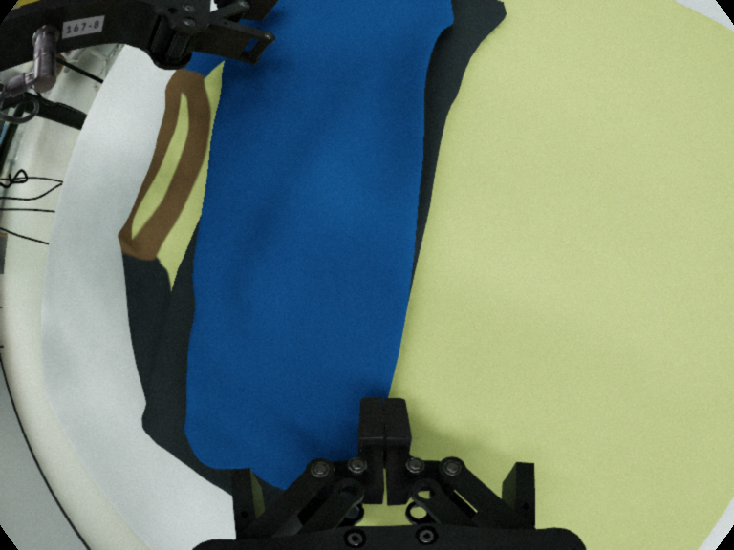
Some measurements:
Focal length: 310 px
How far does the spot at (x=606, y=210) lie from the point of view of this shot? approximately 3.6 inches
Please tell me the depth of the spot at (x=613, y=362) as seen from the camera. approximately 3.5 inches
Need depth of the spot at (x=256, y=250) from the camera. approximately 4.7 inches
The spot at (x=440, y=198) is how far from the camera? approximately 4.3 inches
the spot at (x=596, y=447) or the spot at (x=69, y=213) nearer to camera the spot at (x=596, y=447)
From the viewpoint of this shot, is the spot at (x=542, y=81) under 3 inches away? (yes/no) no
How far apart are the spot at (x=542, y=81) and the spot at (x=613, y=362) in real space, point to point? approximately 4.7 inches
